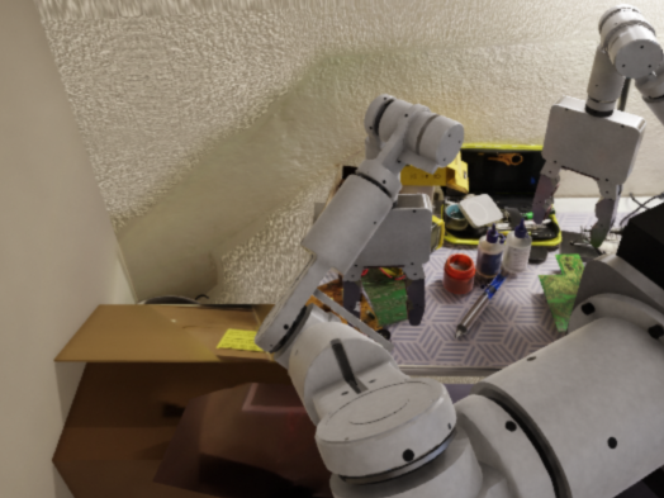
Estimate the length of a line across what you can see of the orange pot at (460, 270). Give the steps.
Actual span ≈ 8.5 cm
Opposite edges: (456, 293), (461, 253)
Span in the image = sqrt((461 - 456)^2 + (293 - 253)^2) = 40 px
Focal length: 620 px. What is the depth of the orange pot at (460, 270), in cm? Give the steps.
Distance = focal length * actual span / span in the image = 620 * 8.5 / 40 = 131.8 cm
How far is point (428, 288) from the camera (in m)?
1.329
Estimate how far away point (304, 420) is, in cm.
126.1
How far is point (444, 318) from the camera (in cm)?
126.2
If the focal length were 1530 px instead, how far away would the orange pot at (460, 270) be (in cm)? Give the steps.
Distance = focal length * actual span / span in the image = 1530 * 8.5 / 40 = 325.1 cm
